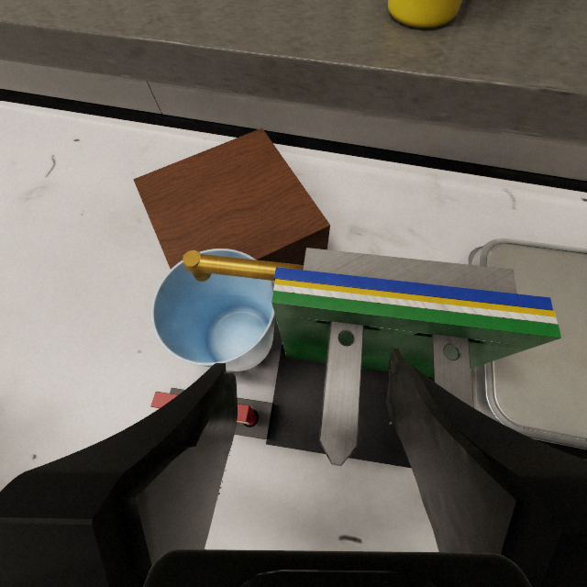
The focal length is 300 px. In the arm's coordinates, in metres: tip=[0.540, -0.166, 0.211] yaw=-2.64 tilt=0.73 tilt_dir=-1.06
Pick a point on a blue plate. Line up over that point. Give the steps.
Blue plate: pixel (486, 298)
Where the gripper would land: (307, 402)
Gap right in the image ≈ 0.076 m
Gap up in the image ≈ 0.035 m
Image right, in the arm's axes = (cos(yaw), sin(yaw)) = (cos(-2.64), sin(-2.64)) = (-0.877, -0.481)
Image up, in the arm's axes = (-sin(yaw), cos(yaw)) = (0.481, -0.877)
Move = gap right × image right + gap up × image up = 0.076 × (-0.877, -0.481) + 0.035 × (0.481, -0.877) = (-0.050, -0.067) m
Target = tip + move = (0.540, -0.166) + (-0.050, -0.067) = (0.490, -0.233) m
Length of the move = √((-0.050)² + (-0.067)²) = 0.084 m
Lined up before the move (within 0.02 m)? 0.084 ≥ 0.02, so no
